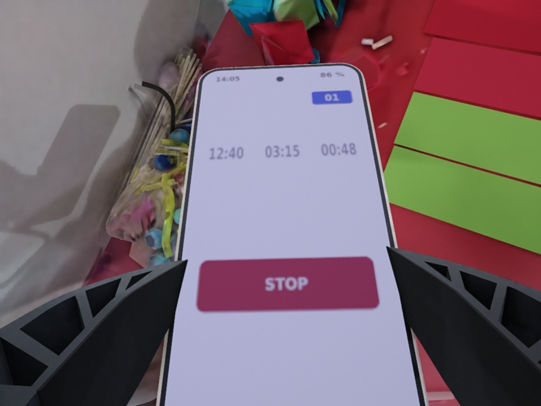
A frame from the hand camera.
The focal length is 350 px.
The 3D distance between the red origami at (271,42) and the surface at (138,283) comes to 16.9 inches.
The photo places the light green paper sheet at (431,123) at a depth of 17.9 inches.
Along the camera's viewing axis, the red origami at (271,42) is 18.0 inches out.
